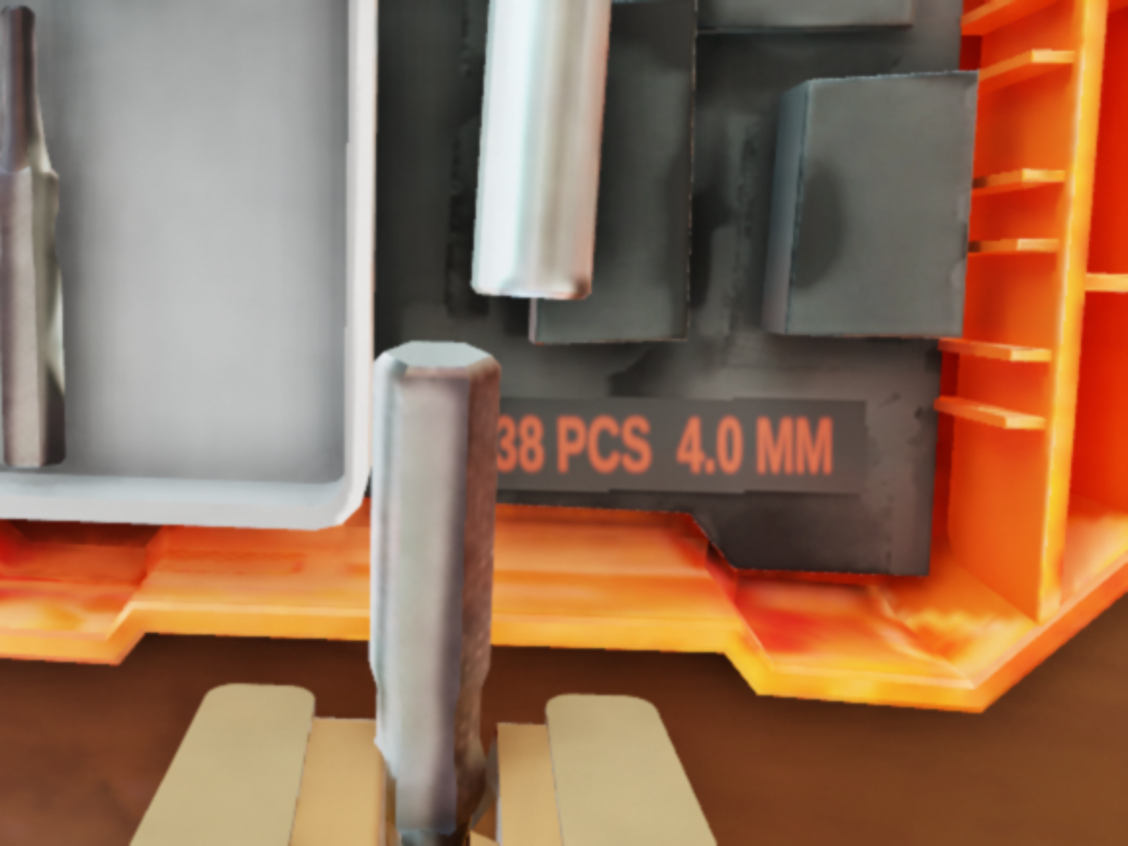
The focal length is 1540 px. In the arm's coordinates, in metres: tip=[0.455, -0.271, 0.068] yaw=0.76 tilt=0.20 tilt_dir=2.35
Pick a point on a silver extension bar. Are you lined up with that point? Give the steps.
Silver extension bar: at (527, 147)
Spot straight below the gripper: (434, 595)
Error right in the image ~ 0.004 m
Error up in the image ~ 0.031 m
Image right, in the arm's axes = (cos(yaw), sin(yaw)) = (cos(0.76), sin(0.76)) = (0.725, 0.689)
Image up, in the arm's axes = (-sin(yaw), cos(yaw)) = (-0.689, 0.725)
Move = error right * image right + error up * image up = 0.004 * (0.725, 0.689) + 0.031 * (-0.689, 0.725) = (-0.018, 0.025) m
Target = tip + move = (0.455, -0.271) + (-0.018, 0.025) = (0.437, -0.246) m
Length of the move = sqrt((-0.018)**2 + 0.025**2) = 0.031 m
Lined up (within 0.02 m)? 0.031 >= 0.02, so no
